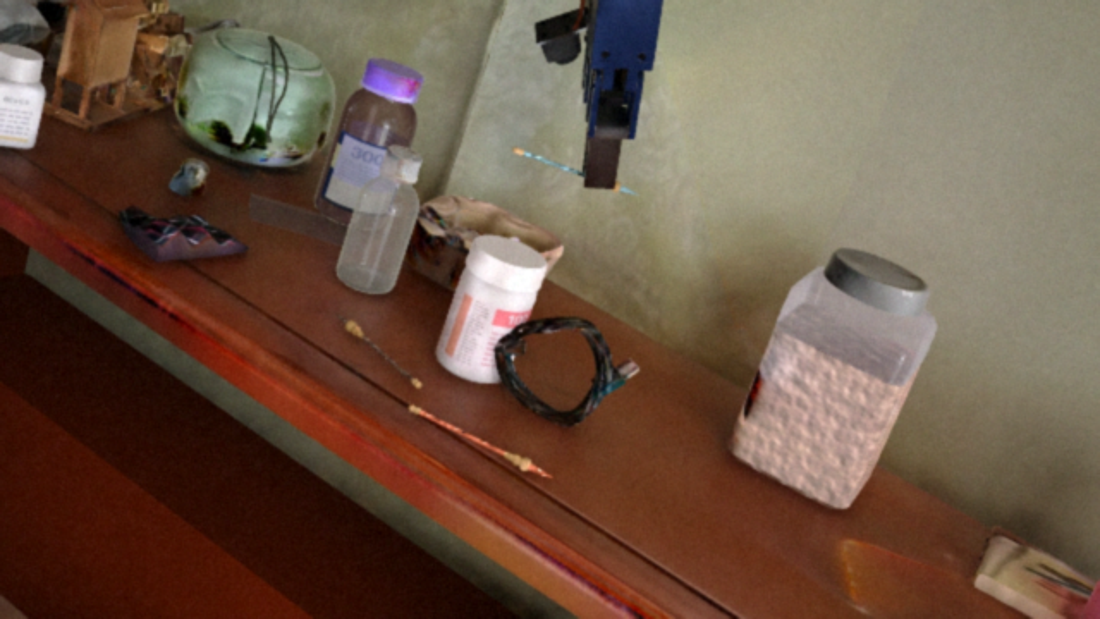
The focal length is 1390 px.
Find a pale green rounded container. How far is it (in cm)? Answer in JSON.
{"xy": [205, 85], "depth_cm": 116.4}
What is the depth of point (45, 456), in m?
1.305
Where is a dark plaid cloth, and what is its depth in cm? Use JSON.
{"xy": [176, 232], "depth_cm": 96.0}
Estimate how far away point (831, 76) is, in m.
1.080
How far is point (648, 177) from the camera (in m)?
1.171
